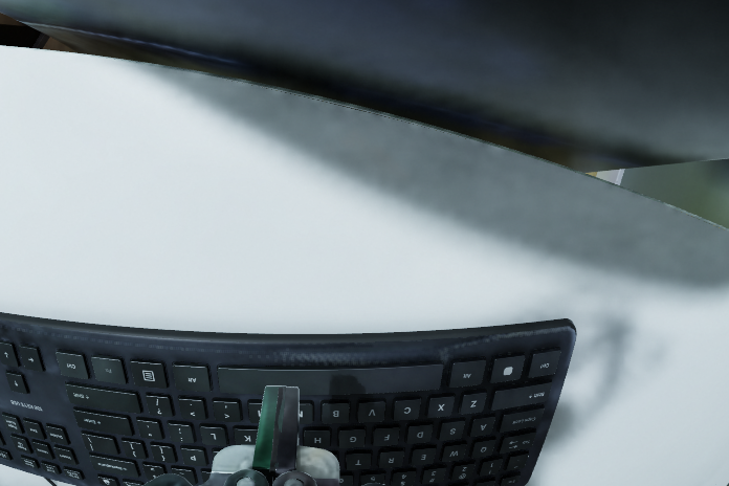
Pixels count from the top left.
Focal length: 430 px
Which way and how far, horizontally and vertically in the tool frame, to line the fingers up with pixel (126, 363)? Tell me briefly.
Move 8.9 centimeters to the left and 3.3 centimeters down.
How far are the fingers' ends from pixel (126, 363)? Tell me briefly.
That's about 11.0 centimeters.
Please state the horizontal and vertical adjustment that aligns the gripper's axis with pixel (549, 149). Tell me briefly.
About 14.9 centimeters to the right and 7.2 centimeters up.
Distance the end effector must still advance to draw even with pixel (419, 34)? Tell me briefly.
1.9 centimeters.
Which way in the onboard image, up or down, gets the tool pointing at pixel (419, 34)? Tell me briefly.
Move up in the image.
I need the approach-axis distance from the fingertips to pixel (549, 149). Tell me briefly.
11.4 centimeters.
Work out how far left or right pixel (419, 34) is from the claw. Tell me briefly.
Roughly 4.3 centimeters to the right.
